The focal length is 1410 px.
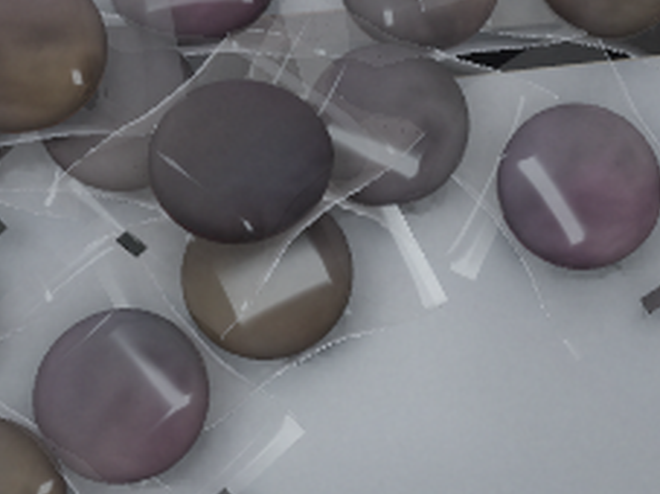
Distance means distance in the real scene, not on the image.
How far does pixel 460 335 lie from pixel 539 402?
2.8 centimetres

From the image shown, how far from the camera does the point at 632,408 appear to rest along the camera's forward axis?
0.384 m

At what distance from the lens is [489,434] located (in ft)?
1.250

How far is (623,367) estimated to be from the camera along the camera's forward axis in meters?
0.386

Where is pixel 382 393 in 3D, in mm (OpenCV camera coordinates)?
(14, 40, 382)

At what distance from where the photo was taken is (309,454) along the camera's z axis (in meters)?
0.378

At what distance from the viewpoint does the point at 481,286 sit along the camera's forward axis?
0.389 m

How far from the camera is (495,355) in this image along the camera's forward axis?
385 millimetres

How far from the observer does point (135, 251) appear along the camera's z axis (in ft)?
1.153

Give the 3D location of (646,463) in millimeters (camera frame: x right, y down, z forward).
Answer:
(87, 59, 381)

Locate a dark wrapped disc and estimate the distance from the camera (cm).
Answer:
(251, 190), 34.9 cm

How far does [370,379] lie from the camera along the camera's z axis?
15.07 inches
